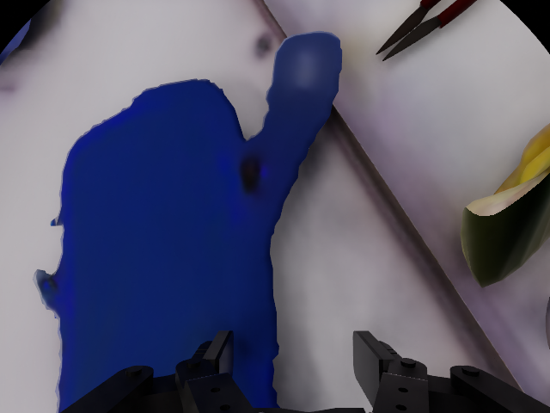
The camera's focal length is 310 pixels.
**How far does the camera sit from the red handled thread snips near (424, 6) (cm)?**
Approximately 19.2 cm.

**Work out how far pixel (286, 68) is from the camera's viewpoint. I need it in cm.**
Approximately 16.9 cm.

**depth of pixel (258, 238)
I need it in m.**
Approximately 0.163 m.

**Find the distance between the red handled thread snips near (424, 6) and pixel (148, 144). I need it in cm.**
Approximately 19.6 cm.

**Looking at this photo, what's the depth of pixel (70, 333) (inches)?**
Approximately 8.5 in.

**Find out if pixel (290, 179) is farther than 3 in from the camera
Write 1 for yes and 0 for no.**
1

